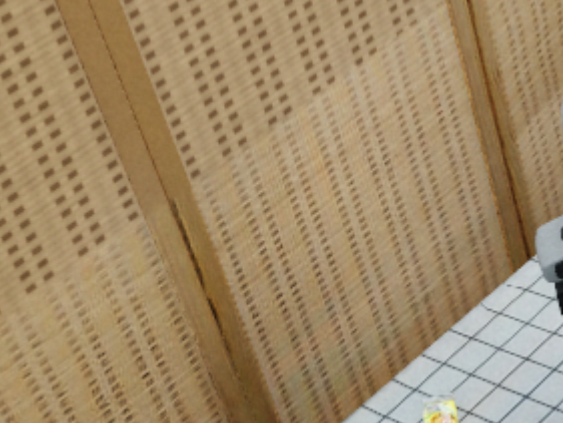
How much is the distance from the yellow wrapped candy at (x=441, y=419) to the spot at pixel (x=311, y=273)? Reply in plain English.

The estimated distance from the spot at pixel (x=311, y=273) to the yellow wrapped candy at (x=441, y=419) is 0.40 m.

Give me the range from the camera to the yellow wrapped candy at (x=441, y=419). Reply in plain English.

Looking through the camera, the yellow wrapped candy at (x=441, y=419) is about 1.53 m away.

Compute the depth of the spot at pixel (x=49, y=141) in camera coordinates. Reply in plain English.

The spot at pixel (x=49, y=141) sits 1.60 m from the camera.

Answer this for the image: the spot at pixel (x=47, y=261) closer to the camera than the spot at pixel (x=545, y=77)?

Yes.

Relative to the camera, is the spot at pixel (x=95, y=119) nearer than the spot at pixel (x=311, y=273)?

Yes.

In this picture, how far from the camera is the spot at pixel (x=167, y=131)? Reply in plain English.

The camera's distance to the spot at pixel (x=167, y=131) comes out to 1.69 m.

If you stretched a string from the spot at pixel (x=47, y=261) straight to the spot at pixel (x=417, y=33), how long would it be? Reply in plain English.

The 3D distance between the spot at pixel (x=47, y=261) and the spot at pixel (x=417, y=33) comes to 0.57 m.

